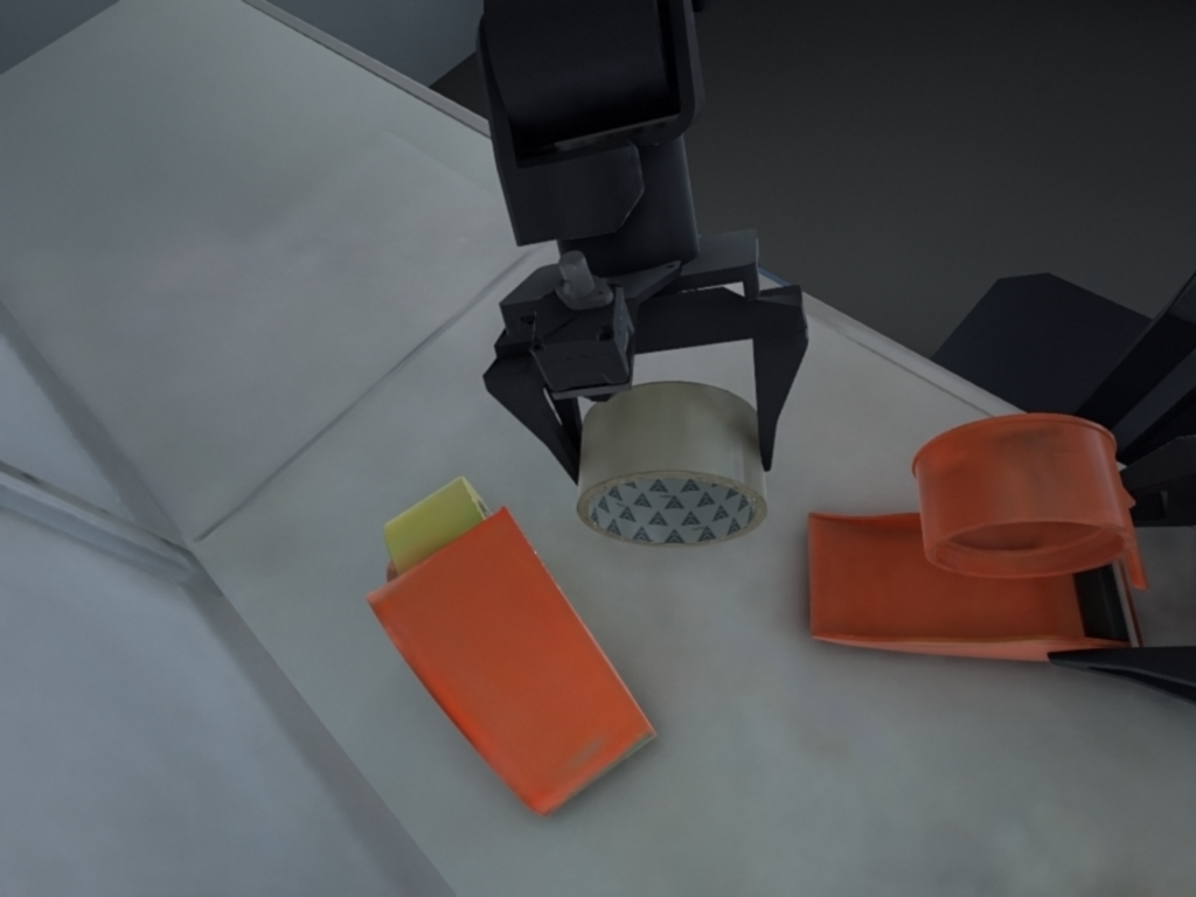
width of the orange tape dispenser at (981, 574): 15 cm.
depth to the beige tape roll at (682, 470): 28 cm.
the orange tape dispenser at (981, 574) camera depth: 31 cm.
